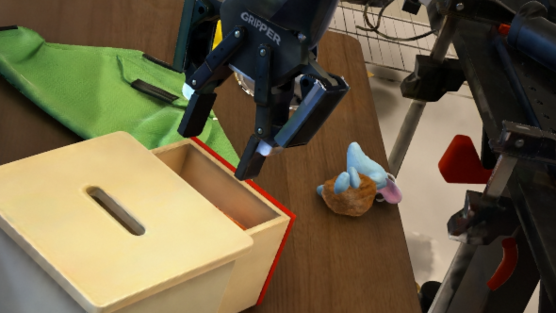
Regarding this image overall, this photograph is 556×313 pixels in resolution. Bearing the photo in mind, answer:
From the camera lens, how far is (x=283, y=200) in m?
1.152

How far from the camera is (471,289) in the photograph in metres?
1.399

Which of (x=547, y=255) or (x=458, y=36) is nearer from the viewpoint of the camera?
(x=547, y=255)

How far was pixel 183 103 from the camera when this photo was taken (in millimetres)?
1204

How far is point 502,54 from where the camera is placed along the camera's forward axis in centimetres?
133.8

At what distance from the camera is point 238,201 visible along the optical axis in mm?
993

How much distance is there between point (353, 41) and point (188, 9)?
0.535 metres

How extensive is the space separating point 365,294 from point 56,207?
31.2 centimetres

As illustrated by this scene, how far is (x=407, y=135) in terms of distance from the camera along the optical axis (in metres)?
1.437

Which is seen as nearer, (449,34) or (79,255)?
(79,255)

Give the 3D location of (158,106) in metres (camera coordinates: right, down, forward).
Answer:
(-0.114, -0.048, 1.215)

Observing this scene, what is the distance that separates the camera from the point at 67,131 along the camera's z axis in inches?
45.23

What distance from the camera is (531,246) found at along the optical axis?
1.087 m

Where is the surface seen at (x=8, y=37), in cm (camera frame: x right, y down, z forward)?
(-25.7, -11.4, 121.6)

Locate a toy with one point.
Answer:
(352, 188)

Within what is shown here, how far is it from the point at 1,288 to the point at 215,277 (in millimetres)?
149

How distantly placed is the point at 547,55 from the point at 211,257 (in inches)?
21.46

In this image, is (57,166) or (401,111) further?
(401,111)
